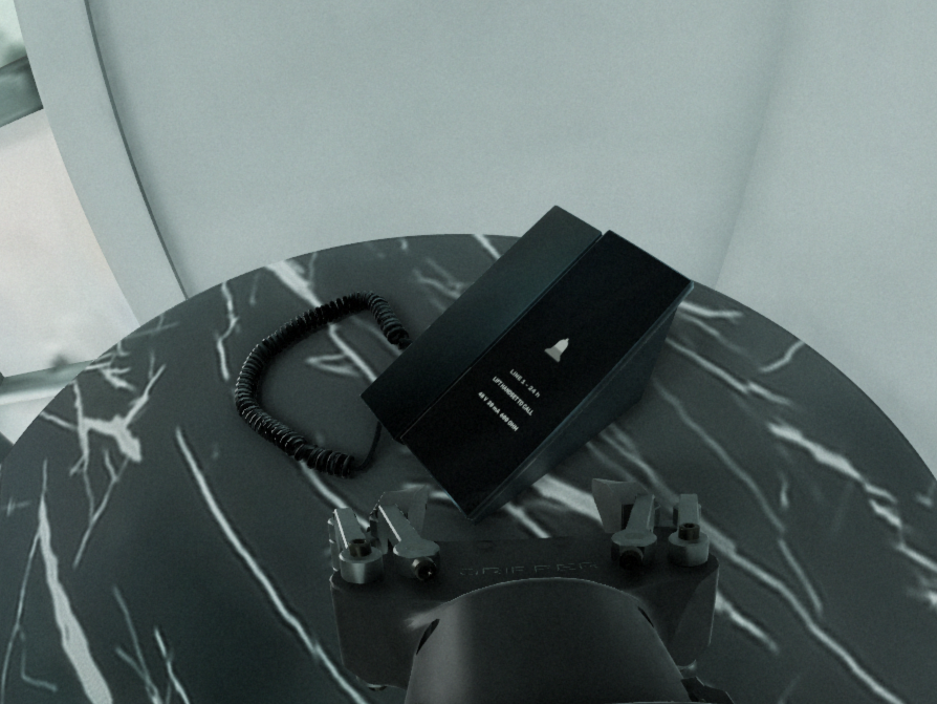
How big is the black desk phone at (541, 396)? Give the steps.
Real span ~ 19.1 cm
Edges: (445, 493), (671, 267)
Span in the image = sqrt((671 - 445)**2 + (493 - 267)**2) = 320 px
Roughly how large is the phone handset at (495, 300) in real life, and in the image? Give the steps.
Real span ~ 19.0 cm
Edges: (379, 422), (575, 216)
Span in the image = sqrt((575 - 379)**2 + (422 - 216)**2) = 284 px
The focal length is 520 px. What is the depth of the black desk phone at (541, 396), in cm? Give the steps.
Depth = focal length * real span / span in the image = 520 * 19.1 / 320 = 31.0 cm
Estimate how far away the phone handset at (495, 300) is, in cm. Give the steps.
Depth = focal length * real span / span in the image = 520 * 19.0 / 284 = 34.8 cm
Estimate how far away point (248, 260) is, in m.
0.726
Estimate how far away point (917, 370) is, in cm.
49.8
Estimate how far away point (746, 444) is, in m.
0.333
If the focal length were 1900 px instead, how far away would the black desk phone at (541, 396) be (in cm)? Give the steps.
Depth = focal length * real span / span in the image = 1900 * 19.1 / 320 = 113.4 cm
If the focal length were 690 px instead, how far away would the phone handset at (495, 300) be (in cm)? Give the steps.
Depth = focal length * real span / span in the image = 690 * 19.0 / 284 = 46.2 cm
